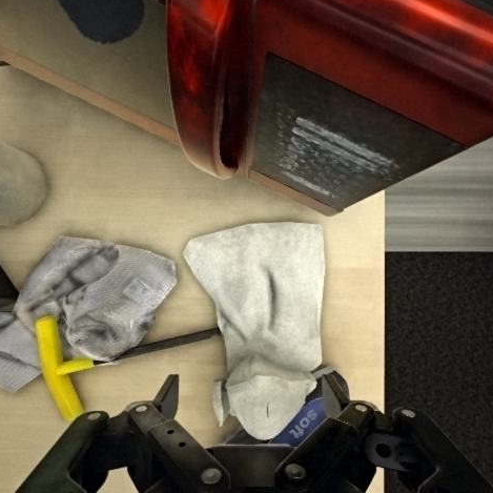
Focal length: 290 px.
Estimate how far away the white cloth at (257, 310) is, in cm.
31.8
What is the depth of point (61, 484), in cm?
8.9
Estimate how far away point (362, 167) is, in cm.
19.9
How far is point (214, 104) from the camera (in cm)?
15.2
